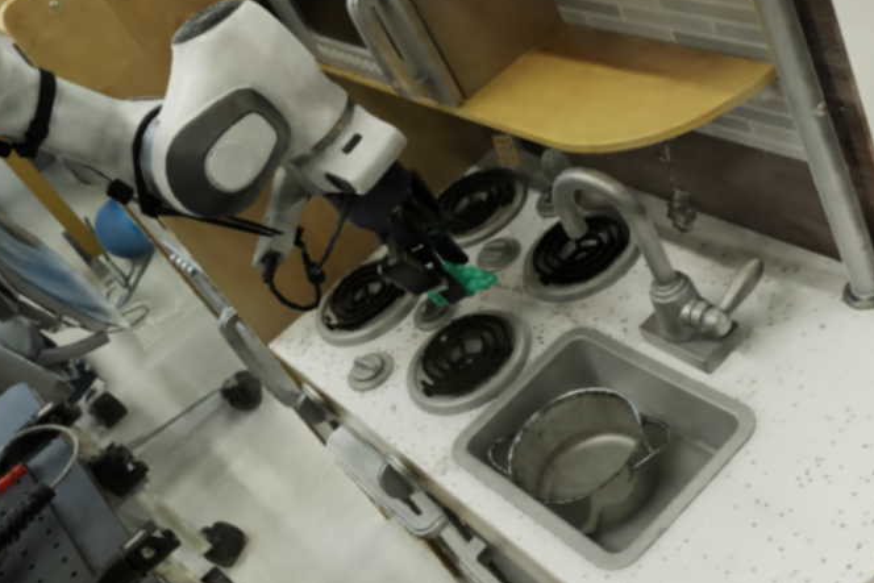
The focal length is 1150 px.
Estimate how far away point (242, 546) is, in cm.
196.3
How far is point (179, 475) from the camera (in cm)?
221.4
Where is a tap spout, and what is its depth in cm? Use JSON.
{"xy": [565, 207], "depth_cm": 100.3}
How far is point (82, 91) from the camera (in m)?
0.962
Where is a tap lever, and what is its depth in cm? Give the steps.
Location: (744, 279)
Endpoints: (697, 331), (763, 265)
Apparent span = √((763 − 697)² + (331 − 265)²) = 93 px
Real span ≈ 8.0 cm
Distance = focal length × real span ÷ apparent span = 1150 × 8.0 ÷ 93 = 98.9 cm
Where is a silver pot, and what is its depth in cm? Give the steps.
Location: (558, 461)
Endpoints: (533, 413), (646, 494)
Apparent span = √((646 − 533)² + (494 − 413)²) = 139 px
Real span ≈ 13.4 cm
Distance = focal length × real span ÷ apparent span = 1150 × 13.4 ÷ 139 = 110.9 cm
